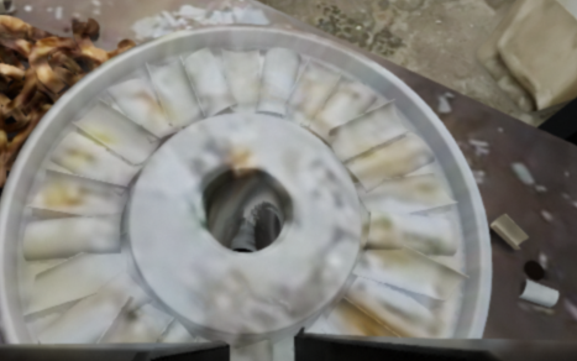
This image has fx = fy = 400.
**Estimate the real-world distance between the spot at [245, 5] and the spot at [188, 158]. [inches] No need to be exact.**
7 inches.

**Estimate the real-world distance between the spot at [98, 136] and the spot at [40, 61]. [inches] No need to be exact.**
5 inches.

**Estimate the real-world distance between the spot at [54, 29] and the spot at [124, 322]. [inches] No need to be exact.**
8 inches.

**Work out how far the spot at [213, 55] is from the camera's viewpoint. [inches] No need to be exact.**
5 inches.

**By what amount is the spot at [40, 61] deeper than the spot at [188, 158], in inches? No need to be exact.**
3 inches.

**What's the depth of the spot at [245, 5] in this frame, in inches? No need to be exact.**
10 inches.

**Tell me the distance from the camera to the spot at [98, 136]. [inches] No need to be exact.**
5 inches.

**What's the z-distance of the spot at [54, 29] from the camera, in inches? No need to be exact.**
9 inches.

